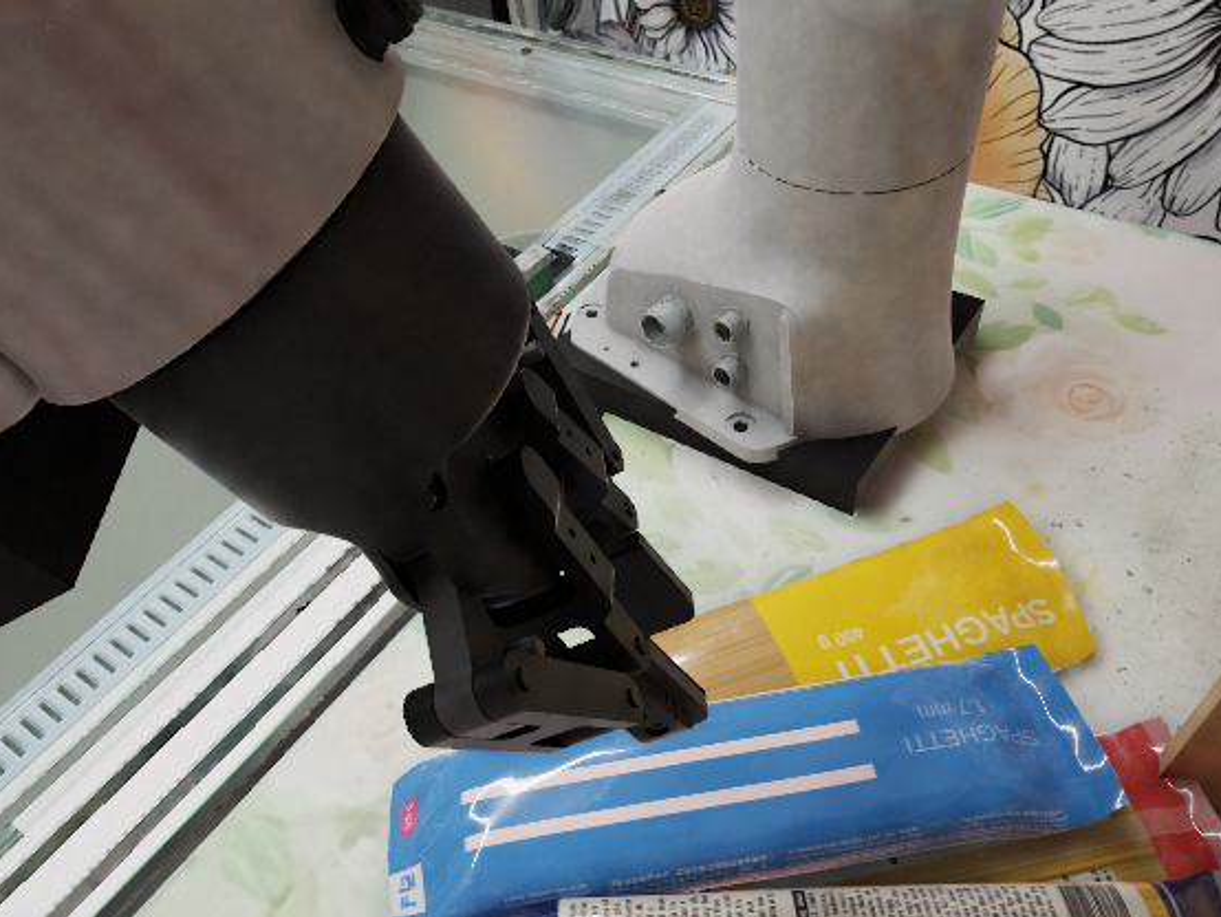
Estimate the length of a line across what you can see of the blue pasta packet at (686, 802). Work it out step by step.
Physical span ≈ 28.2 cm
Edge pixels: (388, 856), (1090, 730)
Span in pixels = √((1090 - 388)² + (856 - 730)²) = 713 px
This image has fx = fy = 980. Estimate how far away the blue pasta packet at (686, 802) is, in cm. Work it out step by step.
Distance from the camera = focal length · physical span / span in pixels = 980 · 28.2 / 713 = 38.8 cm
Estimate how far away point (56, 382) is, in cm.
15.3
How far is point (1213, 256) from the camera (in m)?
0.627
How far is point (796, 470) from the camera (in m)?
0.517
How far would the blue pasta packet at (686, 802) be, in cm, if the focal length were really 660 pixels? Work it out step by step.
Distance from the camera = focal length · physical span / span in pixels = 660 · 28.2 / 713 = 26.1 cm
